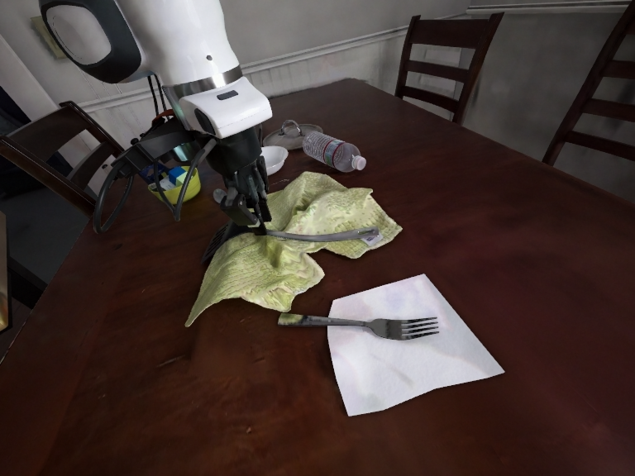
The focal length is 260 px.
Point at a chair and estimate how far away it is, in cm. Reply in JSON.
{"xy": [64, 121], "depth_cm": 82.6}
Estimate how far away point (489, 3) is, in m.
1.12
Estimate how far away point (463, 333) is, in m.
0.31
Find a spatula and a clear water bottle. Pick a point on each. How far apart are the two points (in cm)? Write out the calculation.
Spatula: at (271, 232), depth ≈ 45.4 cm
Clear water bottle: at (327, 149), depth ≈ 61.0 cm
Offset across the image ≈ 22.1 cm
Depth offset = 61.0 - 45.4 = 15.6 cm
Distance = √(offset across the image² + depth offset²) = √(22.1² + 15.6²) = 27.1 cm
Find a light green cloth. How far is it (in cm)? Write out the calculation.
Position in the image: (317, 205)
Edge pixels: (190, 313), (371, 188)
Span in the image = √((371 - 190)² + (313 - 188)²) = 220 px
True span ≈ 37.5 cm
Depth = focal length · true span / span in the image = 260 · 37.5 / 220 = 44.3 cm
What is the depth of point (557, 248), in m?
0.37
